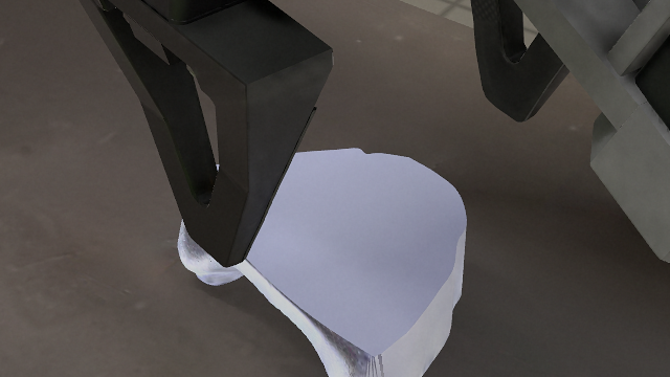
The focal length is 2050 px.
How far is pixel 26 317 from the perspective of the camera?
1.587 feet

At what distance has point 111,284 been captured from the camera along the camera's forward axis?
495 mm

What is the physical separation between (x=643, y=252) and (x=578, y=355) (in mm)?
44

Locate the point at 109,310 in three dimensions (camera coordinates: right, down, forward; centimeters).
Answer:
(-5.4, 2.9, 48.7)

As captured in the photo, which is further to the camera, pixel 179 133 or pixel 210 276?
pixel 210 276

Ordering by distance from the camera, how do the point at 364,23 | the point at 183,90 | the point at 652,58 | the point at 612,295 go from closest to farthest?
1. the point at 652,58
2. the point at 183,90
3. the point at 612,295
4. the point at 364,23

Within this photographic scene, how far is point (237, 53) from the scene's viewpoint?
0.372m

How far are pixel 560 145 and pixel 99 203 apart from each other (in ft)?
0.409

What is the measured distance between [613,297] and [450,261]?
2.24 inches

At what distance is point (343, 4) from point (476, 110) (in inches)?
2.51

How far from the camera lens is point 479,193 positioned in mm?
530

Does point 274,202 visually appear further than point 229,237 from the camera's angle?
Yes

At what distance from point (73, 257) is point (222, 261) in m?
0.078

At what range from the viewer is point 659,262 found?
0.510 m

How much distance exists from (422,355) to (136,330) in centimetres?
7.1

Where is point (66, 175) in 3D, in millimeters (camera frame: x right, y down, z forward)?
(-69, -3, 529)

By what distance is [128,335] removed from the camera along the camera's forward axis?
0.480 metres

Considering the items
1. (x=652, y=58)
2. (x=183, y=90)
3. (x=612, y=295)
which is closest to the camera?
(x=652, y=58)

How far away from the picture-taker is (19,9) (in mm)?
592

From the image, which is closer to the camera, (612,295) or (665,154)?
(665,154)

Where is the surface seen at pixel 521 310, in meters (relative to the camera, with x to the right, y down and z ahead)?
(0.045, 0.029, 0.493)

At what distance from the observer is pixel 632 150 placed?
36.3 centimetres

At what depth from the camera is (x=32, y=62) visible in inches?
22.46
